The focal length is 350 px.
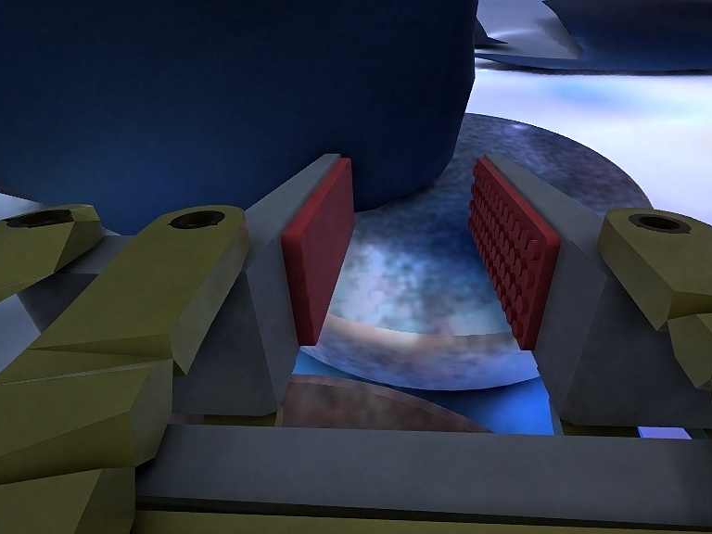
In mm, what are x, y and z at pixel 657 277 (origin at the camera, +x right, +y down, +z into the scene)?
(26, 1, 28)

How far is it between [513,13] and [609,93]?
17.05 inches

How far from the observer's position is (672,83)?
0.885ft

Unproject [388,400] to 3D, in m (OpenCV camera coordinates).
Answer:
(0.007, 0.026, 0.069)

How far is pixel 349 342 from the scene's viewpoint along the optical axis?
0.086m

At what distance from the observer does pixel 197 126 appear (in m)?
0.109

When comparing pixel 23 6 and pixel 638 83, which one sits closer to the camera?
pixel 23 6

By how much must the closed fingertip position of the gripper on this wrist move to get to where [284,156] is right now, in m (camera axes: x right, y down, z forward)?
(-0.038, -0.013, 0.007)

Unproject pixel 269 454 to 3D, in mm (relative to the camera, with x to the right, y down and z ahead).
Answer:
(-5, 11, 22)

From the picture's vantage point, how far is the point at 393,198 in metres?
0.118

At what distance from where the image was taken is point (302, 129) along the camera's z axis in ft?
0.344

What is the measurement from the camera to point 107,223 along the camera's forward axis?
133 millimetres

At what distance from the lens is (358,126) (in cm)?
10.3

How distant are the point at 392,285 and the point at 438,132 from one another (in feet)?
0.168

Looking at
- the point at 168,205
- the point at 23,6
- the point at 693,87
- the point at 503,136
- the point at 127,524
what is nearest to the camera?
the point at 127,524

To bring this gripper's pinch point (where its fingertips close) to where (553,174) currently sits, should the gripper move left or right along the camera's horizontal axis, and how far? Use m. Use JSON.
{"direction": "right", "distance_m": 0.060}

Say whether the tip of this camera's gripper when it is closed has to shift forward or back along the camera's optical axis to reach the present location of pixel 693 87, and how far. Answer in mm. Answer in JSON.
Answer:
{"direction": "forward", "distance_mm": 158}

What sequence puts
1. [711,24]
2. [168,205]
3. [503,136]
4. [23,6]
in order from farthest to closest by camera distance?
[711,24] > [503,136] > [168,205] > [23,6]

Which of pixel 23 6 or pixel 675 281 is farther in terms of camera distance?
pixel 23 6

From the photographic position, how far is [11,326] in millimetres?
128

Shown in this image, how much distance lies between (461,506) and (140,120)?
0.417 feet

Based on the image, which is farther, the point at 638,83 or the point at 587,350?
the point at 638,83

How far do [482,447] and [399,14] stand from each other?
0.332ft

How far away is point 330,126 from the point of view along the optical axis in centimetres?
10.4

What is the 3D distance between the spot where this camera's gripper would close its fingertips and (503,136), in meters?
0.084

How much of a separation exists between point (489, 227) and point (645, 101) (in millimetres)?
272

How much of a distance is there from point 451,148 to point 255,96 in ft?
0.212
